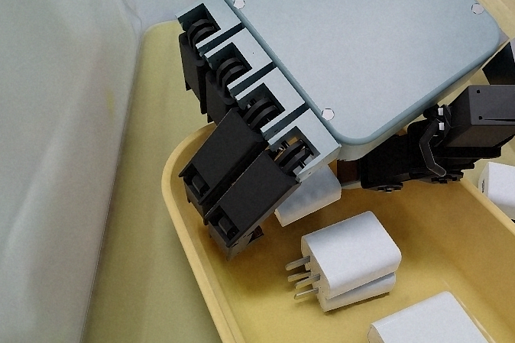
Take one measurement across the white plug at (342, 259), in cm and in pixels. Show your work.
Actual size ≈ 3.8 cm
Opposite edges: (328, 226), (354, 287)
Size in the image = √((354 − 328)² + (287 − 226)²) = 66 px
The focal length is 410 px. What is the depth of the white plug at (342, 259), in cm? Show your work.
Distance = focal length × actual size ÷ size in the image = 410 × 3.8 ÷ 66 = 23.6 cm
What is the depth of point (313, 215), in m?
0.30
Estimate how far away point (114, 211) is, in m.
0.32
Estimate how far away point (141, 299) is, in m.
0.27
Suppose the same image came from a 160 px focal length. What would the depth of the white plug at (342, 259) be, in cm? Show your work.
Distance = focal length × actual size ÷ size in the image = 160 × 3.8 ÷ 66 = 9.2 cm
